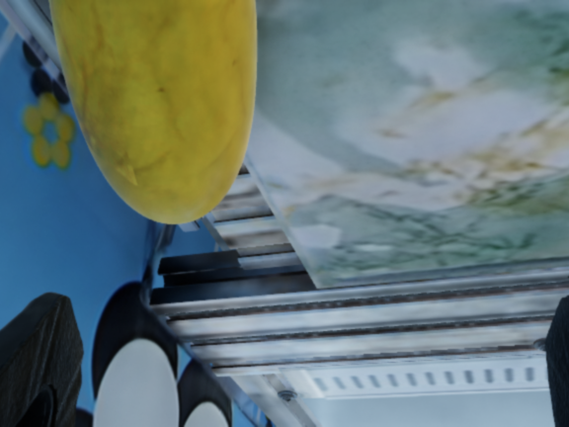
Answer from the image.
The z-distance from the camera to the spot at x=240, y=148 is 19 centimetres.
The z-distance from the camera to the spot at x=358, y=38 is 20 centimetres.
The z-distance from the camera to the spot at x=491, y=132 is 22 centimetres.
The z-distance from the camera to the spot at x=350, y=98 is 21 centimetres.
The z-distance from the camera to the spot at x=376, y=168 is 24 centimetres.
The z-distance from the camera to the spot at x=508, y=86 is 20 centimetres.
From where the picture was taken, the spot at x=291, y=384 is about 40 centimetres away.
